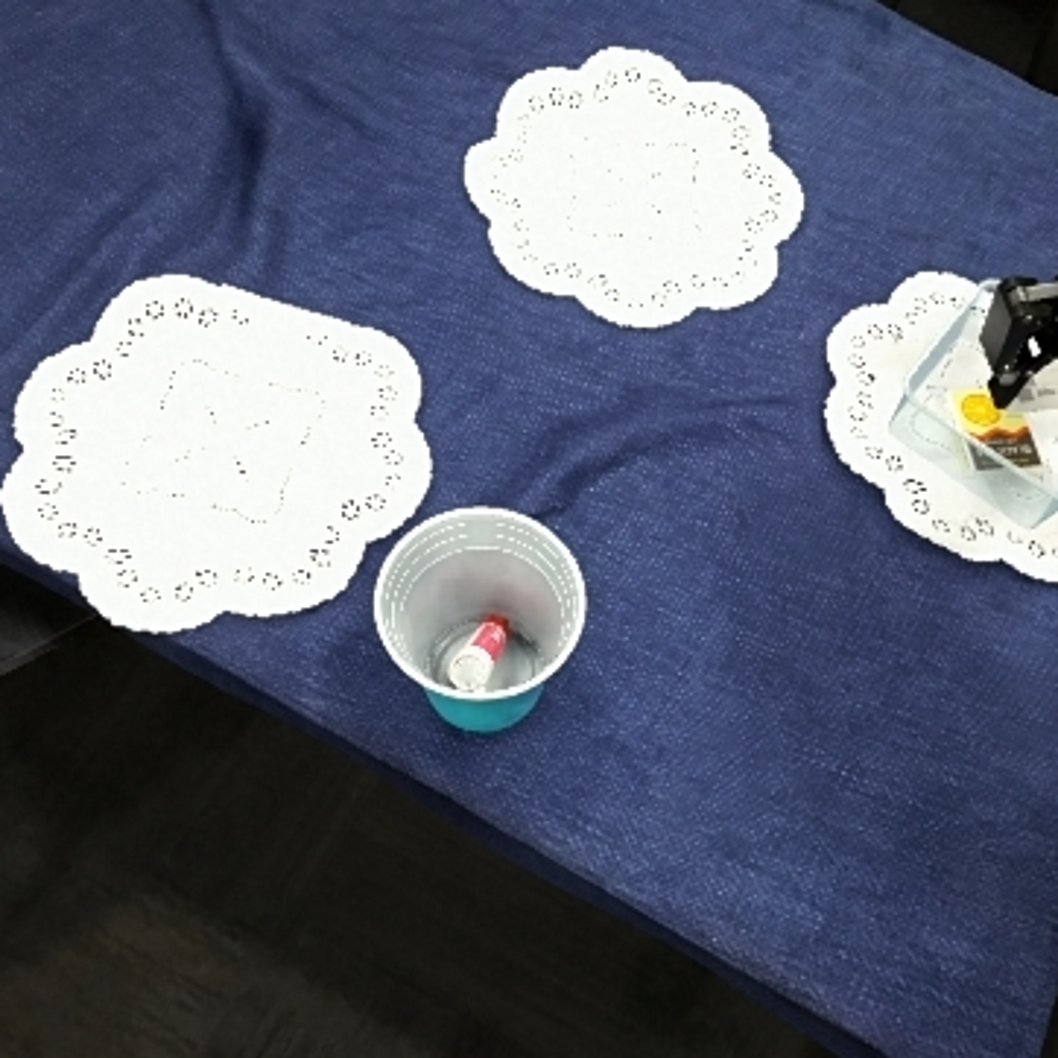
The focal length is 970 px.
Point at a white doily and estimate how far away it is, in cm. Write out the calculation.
Location: (328, 480)
Endpoints: (18, 417), (408, 514)
Size in pixels = sqrt((408 - 18)^2 + (514 - 417)^2) = 402 px
Physical size ≈ 24.4 cm
Depth = focal length * physical size / size in pixels = 970 * 24.4 / 402 = 58.9 cm
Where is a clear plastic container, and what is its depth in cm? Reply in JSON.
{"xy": [945, 451], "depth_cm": 62.9}
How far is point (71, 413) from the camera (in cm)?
59.8
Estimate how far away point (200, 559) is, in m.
0.568
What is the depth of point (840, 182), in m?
0.769
